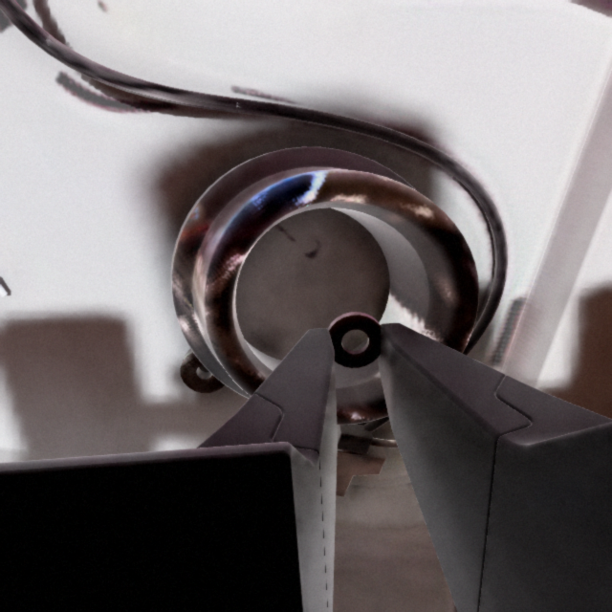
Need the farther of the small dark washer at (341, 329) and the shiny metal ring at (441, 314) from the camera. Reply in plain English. I think the shiny metal ring.
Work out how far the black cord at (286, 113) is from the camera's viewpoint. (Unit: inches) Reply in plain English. 4.9 inches, roughly.
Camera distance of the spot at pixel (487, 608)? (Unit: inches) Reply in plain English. I'd say 2.7 inches.
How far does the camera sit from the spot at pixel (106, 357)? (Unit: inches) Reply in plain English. Estimated at 6.1 inches.
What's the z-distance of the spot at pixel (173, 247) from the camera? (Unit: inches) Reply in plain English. 5.6 inches.
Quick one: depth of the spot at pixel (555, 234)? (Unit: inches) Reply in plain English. Roughly 5.7 inches.
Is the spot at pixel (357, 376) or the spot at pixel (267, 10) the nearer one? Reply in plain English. The spot at pixel (267, 10), by the look of it.
